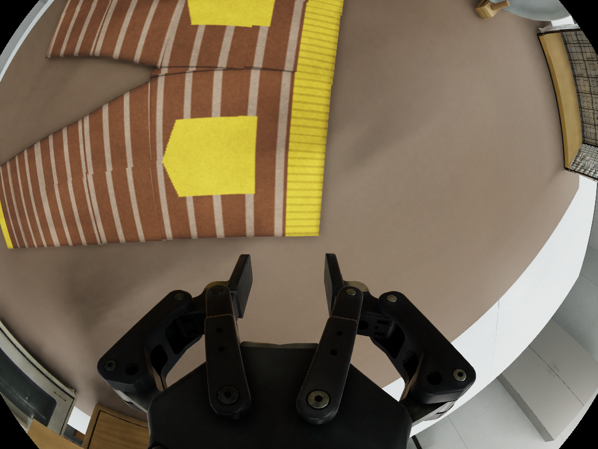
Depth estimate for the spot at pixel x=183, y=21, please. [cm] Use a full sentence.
Measured from the camera, the spot at pixel x=183, y=21 is 13.4 cm away.
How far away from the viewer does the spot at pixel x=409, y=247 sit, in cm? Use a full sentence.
Measured from the camera, the spot at pixel x=409, y=247 is 25.8 cm away.
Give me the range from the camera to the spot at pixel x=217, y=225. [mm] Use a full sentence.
Looking through the camera, the spot at pixel x=217, y=225 is about 207 mm away.
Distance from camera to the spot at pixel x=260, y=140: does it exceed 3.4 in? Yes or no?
Yes.
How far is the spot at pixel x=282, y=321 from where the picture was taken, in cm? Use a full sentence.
The range from the camera to the spot at pixel x=282, y=321 is 26.7 cm.
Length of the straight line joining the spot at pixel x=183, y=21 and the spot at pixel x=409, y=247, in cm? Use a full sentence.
The actual distance between the spot at pixel x=183, y=21 and the spot at pixel x=409, y=247 is close to 33.1 cm.
